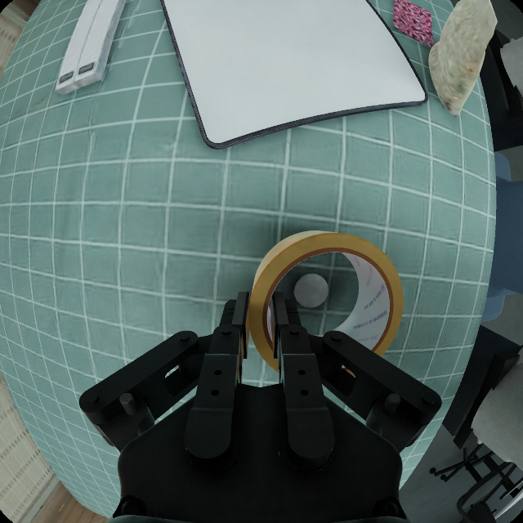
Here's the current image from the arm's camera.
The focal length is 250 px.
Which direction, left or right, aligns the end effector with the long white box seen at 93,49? I'd say left.
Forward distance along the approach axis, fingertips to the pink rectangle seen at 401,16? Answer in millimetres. 123 millimetres along the approach axis.
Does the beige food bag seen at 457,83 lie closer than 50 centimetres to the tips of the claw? yes
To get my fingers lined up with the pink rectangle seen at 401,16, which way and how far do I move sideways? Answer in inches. Should be 6.6 inches to the right.
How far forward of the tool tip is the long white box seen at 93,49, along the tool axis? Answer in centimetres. 9.3 centimetres ahead.
